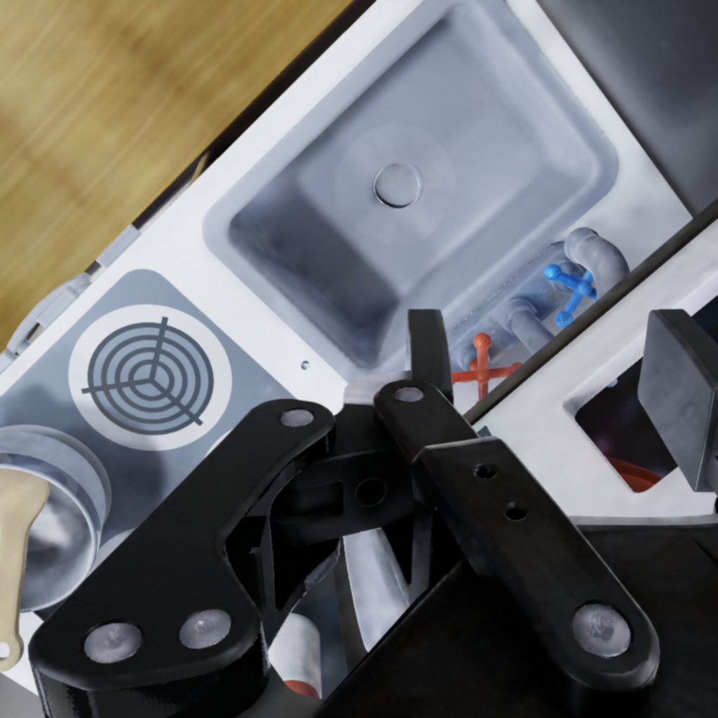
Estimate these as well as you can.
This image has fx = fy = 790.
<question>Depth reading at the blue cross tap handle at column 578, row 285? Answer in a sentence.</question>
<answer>Its depth is about 529 millimeters.</answer>
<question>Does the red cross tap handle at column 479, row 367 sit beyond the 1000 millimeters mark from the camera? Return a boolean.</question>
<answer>False</answer>
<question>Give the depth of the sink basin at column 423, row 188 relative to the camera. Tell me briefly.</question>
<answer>Roughly 620 millimeters.</answer>
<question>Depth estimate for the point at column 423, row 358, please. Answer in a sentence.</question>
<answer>The depth is 143 millimeters.</answer>
